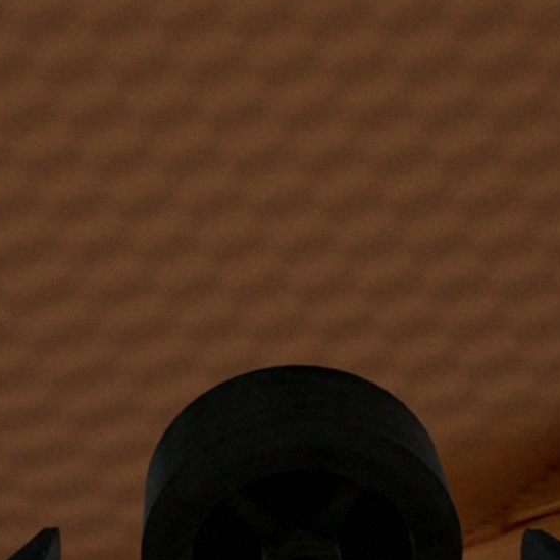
- the point at (96, 72)/the point at (13, 539) farther from lens: point at (13, 539)
- est. distance the point at (13, 539) to the point at (96, 72) (inches): 2.7
- distance from camera to the point at (242, 500) (inches): 5.8
- camera range to the point at (323, 473) (inches): 6.0
- the point at (66, 426) distance from lens (inches): 6.3
